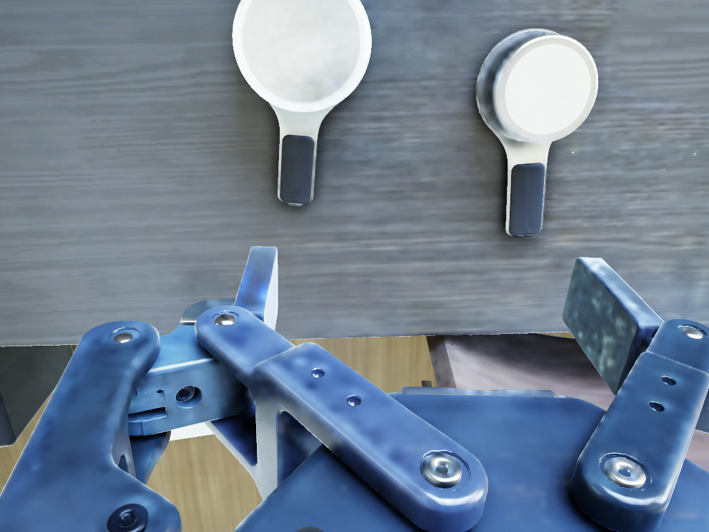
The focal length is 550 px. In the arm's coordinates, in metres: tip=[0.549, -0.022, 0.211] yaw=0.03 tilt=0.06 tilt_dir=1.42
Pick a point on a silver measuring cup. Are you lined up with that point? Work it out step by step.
Silver measuring cup: pixel (543, 64)
Where the gripper would land: (368, 136)
Error right in the image: about 0.102 m
Error up in the image: about 0.054 m
Image right, in the arm's axes = (cos(yaw), sin(yaw)) = (cos(0.03), sin(0.03)) = (1.000, 0.030)
Image up, in the arm's axes = (-sin(yaw), cos(yaw)) = (-0.030, 1.000)
Move = error right * image right + error up * image up = 0.102 * (1.000, 0.030) + 0.054 * (-0.030, 1.000) = (0.100, 0.057) m
Goal = tip + move = (0.549, -0.022) + (0.100, 0.057) = (0.649, 0.035) m
Length of the move = sqrt(0.100^2 + 0.057^2) = 0.115 m
Lined up (within 0.02 m)? 0.115 >= 0.02, so no
